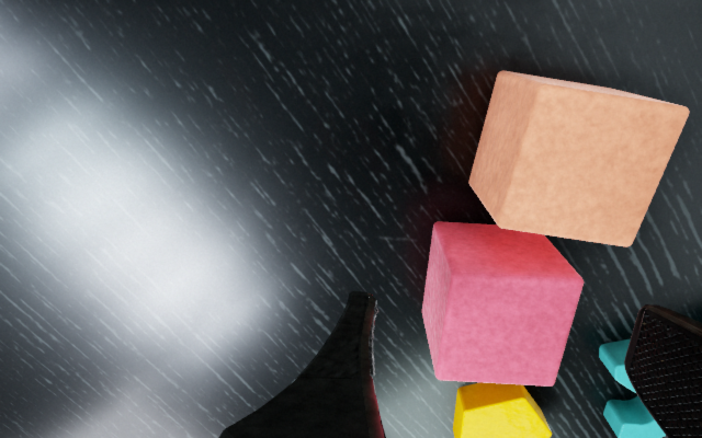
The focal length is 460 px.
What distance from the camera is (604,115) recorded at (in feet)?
0.332

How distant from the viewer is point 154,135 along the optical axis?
141 millimetres

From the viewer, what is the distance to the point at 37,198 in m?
0.150

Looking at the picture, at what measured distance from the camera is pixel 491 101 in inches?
5.18

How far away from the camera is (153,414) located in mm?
185

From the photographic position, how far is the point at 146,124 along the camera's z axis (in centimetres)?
13.9

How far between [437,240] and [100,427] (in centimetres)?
15.9

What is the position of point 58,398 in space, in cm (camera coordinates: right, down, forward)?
(-11.7, 7.2, 18.3)

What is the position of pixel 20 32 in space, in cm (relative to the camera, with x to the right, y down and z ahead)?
(-9.4, -5.3, 13.0)

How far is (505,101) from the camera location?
0.120 meters

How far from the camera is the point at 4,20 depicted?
12.9 centimetres

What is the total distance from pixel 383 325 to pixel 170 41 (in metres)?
0.115

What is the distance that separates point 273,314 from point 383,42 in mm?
99

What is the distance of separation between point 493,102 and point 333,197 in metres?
0.056

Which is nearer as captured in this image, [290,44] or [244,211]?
[290,44]

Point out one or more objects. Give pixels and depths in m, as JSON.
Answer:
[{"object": "orange cube", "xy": [611, 170], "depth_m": 0.106}, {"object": "pinkish-red cube", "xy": [485, 318], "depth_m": 0.123}]

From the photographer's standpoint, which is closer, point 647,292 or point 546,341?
point 546,341
